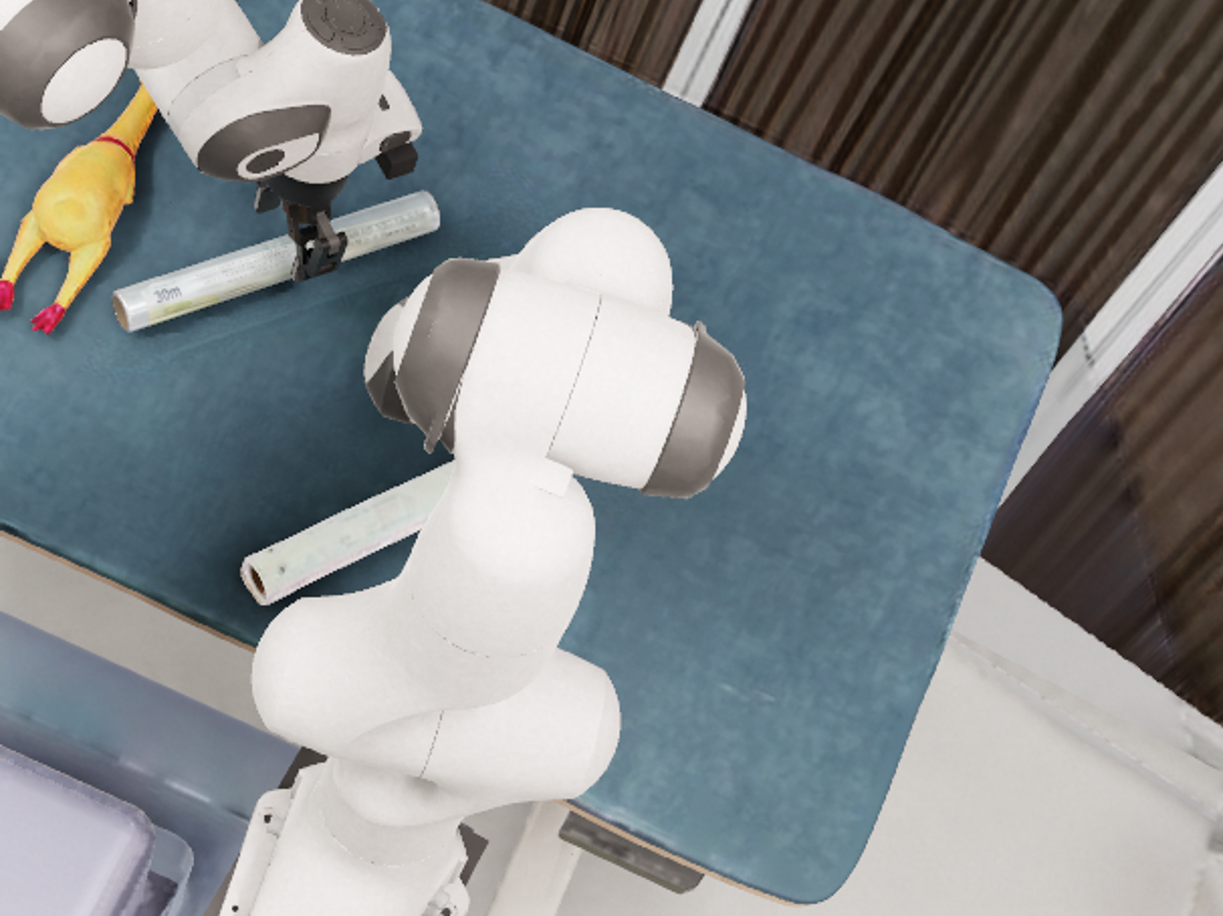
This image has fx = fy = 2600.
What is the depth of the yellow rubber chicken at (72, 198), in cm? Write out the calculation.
Actual span ~ 6.6 cm
Edge pixels: (46, 183), (114, 222)
Apparent span = sqrt((114 - 46)**2 + (222 - 183)**2) = 78 px
Distance = focal length * actual span / apparent span = 2600 * 6.6 / 78 = 220.0 cm
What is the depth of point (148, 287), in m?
2.255
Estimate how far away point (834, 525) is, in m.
2.378
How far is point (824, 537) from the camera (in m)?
2.368
